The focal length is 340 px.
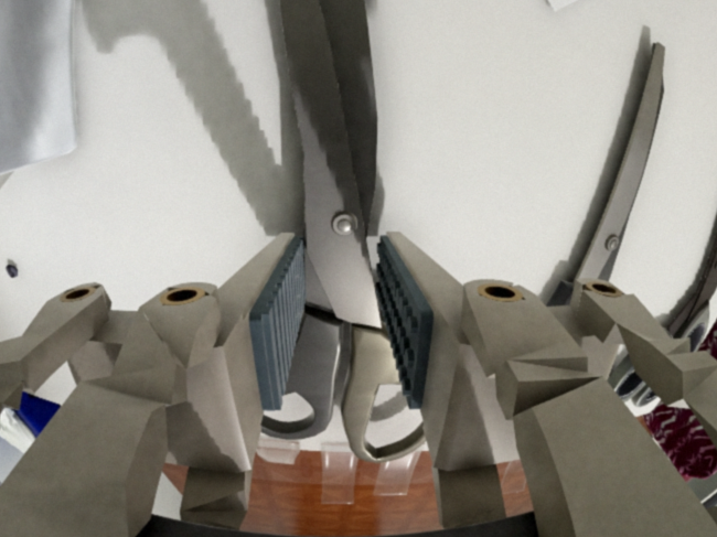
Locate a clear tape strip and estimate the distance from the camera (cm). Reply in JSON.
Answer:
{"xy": [282, 450], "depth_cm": 18.0}

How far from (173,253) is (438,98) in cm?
10.3

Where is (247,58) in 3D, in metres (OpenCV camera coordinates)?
(-0.030, -0.060, 0.081)

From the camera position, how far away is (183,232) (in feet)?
0.354

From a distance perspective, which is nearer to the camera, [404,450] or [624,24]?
[624,24]

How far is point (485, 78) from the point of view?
86mm

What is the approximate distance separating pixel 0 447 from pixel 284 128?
1.641 meters

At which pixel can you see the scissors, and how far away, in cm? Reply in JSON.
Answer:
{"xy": [610, 223], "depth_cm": 10.4}

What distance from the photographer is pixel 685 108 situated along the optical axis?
84mm

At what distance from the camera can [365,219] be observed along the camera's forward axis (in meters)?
0.092

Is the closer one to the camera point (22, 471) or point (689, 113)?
point (22, 471)

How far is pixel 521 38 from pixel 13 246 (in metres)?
0.223

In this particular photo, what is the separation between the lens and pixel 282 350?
0.060 metres

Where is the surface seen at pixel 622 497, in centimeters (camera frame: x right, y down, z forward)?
(1.5, 1.2, 1.2)

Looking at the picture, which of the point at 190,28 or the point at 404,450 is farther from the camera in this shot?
the point at 404,450

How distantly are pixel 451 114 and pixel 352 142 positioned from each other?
0.114 ft

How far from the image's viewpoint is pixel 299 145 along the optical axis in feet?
0.314

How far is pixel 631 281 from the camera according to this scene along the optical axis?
0.417 feet

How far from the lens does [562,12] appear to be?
73mm
